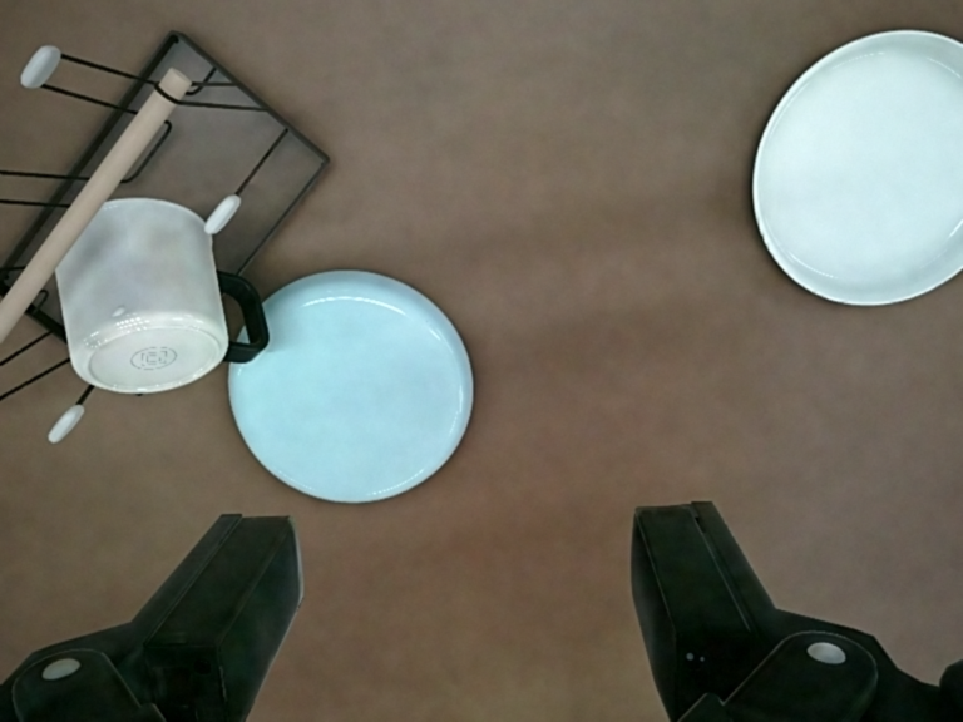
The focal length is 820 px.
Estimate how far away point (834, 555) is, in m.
0.678
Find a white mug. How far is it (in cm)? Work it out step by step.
Pixel: (148, 242)
Edge pixels: (133, 198), (180, 385)
Apparent size = √((180 − 133)² + (385 − 198)²) = 193 px
True size ≈ 11.4 cm
Distance from the camera = focal length × true size / apparent size = 820 × 11.4 / 193 = 48.4 cm
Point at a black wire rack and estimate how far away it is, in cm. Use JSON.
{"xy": [191, 149], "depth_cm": 56.8}
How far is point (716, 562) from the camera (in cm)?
14.0
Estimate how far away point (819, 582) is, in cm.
68.5
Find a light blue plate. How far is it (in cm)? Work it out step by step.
Pixel: (312, 400)
Edge pixels: (298, 489), (407, 286)
Apparent size = √((407 − 298)² + (489 − 286)²) = 230 px
True size ≈ 17.6 cm
Distance from the camera = focal length × true size / apparent size = 820 × 17.6 / 230 = 62.7 cm
